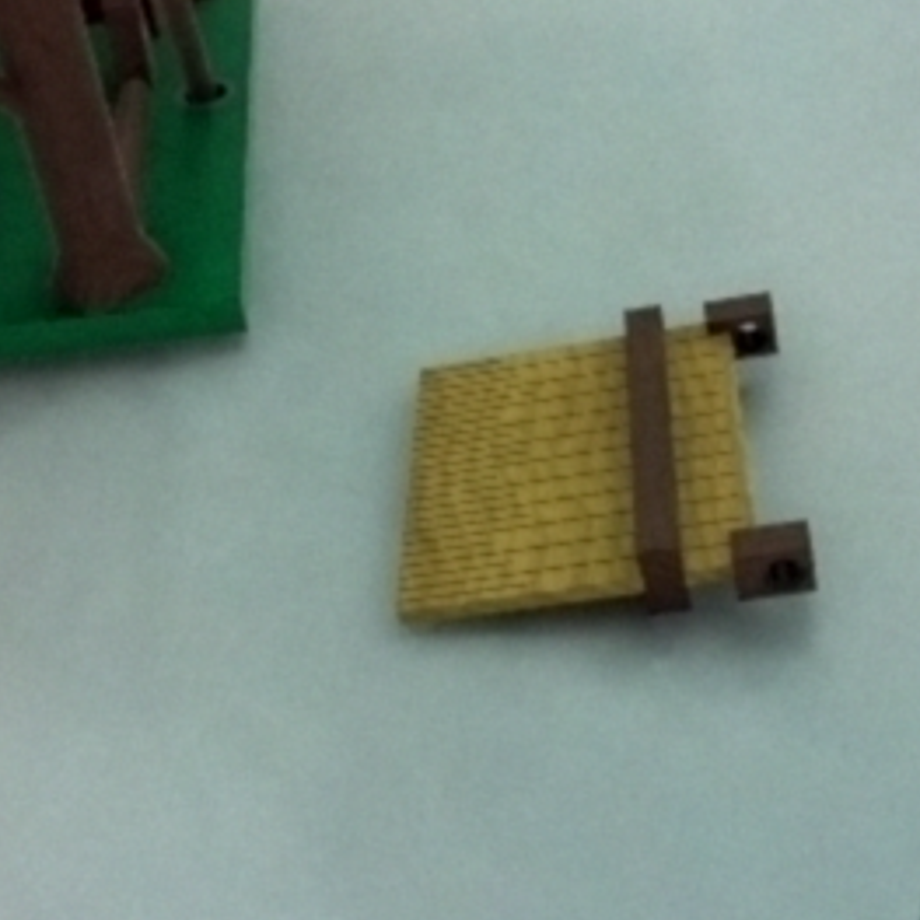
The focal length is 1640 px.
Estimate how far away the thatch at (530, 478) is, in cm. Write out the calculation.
Actual size ≈ 8.5 cm
Opposite edges: (406, 498), (744, 446)
Size in the image = √((744 − 406)² + (498 − 446)²) = 342 px
Depth = focal length × actual size / size in the image = 1640 × 8.5 / 342 = 40.8 cm
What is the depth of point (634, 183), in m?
0.524
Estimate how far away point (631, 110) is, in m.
0.559
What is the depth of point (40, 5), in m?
0.413
